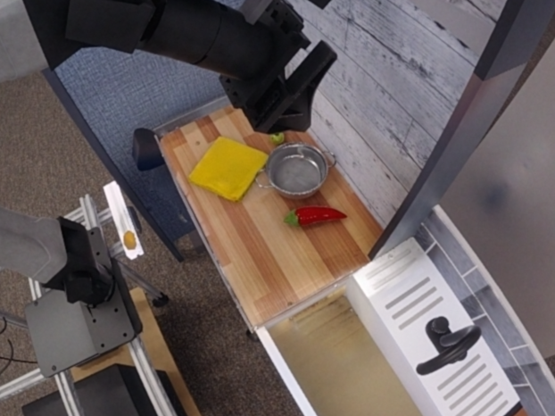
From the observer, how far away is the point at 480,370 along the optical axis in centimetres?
43.9

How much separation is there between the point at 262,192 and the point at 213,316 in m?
0.570

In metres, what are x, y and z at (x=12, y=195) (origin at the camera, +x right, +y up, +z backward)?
(-1.121, 0.059, -1.251)

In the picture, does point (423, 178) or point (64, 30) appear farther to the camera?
point (423, 178)

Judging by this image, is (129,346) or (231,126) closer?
(129,346)

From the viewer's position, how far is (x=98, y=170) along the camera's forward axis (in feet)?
4.189

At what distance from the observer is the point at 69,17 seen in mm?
168

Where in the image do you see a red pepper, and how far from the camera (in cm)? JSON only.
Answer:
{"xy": [305, 217], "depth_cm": 53.7}

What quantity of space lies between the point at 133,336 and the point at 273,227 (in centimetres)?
26.7

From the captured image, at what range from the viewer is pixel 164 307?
1.032 metres

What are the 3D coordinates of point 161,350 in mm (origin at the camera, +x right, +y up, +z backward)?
(-286, -347, -811)

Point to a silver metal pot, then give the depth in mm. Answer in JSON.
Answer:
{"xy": [286, 163], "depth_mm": 611}

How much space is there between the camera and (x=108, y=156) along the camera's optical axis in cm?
64.9

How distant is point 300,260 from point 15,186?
1.381 meters

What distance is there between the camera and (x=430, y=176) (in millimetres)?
330

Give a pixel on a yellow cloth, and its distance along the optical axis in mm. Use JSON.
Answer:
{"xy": [225, 162], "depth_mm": 614}

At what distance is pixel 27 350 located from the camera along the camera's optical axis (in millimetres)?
963

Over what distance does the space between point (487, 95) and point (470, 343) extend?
25.2cm

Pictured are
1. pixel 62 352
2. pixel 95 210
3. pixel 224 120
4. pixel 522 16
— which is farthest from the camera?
pixel 224 120

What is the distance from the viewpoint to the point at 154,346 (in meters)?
0.815
